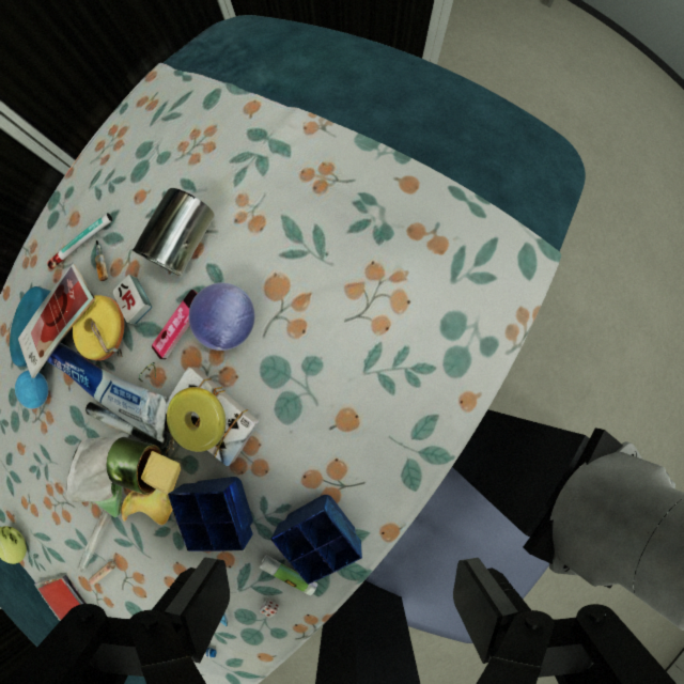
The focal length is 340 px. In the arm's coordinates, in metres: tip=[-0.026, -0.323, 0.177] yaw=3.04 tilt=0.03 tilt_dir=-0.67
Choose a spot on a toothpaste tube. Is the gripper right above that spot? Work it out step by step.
Toothpaste tube: pixel (110, 387)
Going straight down, the gripper lands at: (347, 448)
Gap right in the image ≈ -0.265 m
Gap up in the image ≈ 0.054 m
Image right, in the arm's axes = (cos(yaw), sin(yaw)) = (cos(3.04), sin(3.04)) = (-0.995, 0.101)
Image up, in the arm's axes = (-sin(yaw), cos(yaw)) = (-0.101, -0.995)
Move = gap right × image right + gap up × image up = -0.265 × (-0.995, 0.101) + 0.054 × (-0.101, -0.995) = (0.258, -0.080) m
Goal = tip + move = (-0.026, -0.323) + (0.258, -0.080) = (0.232, -0.403) m
Length of the move = √(0.258² + (-0.080)²) = 0.270 m
Lined up (within 0.02 m)? 0.270 ≥ 0.02, so no
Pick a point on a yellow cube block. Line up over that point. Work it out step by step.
Yellow cube block: pixel (167, 468)
Going straight down, the gripper lands at: (347, 448)
Gap right in the image ≈ -0.185 m
Gap up in the image ≈ -0.025 m
Image right, in the arm's axes = (cos(yaw), sin(yaw)) = (cos(3.04), sin(3.04)) = (-0.995, 0.101)
Image up, in the arm's axes = (-sin(yaw), cos(yaw)) = (-0.101, -0.995)
Move = gap right × image right + gap up × image up = -0.185 × (-0.995, 0.101) + (-0.025) × (-0.101, -0.995) = (0.187, 0.006) m
Goal = tip + move = (-0.026, -0.323) + (0.187, 0.006) = (0.161, -0.317) m
Length of the move = √(0.187² + 0.006²) = 0.187 m
Already lined up (within 0.02 m)? 0.187 ≥ 0.02, so no
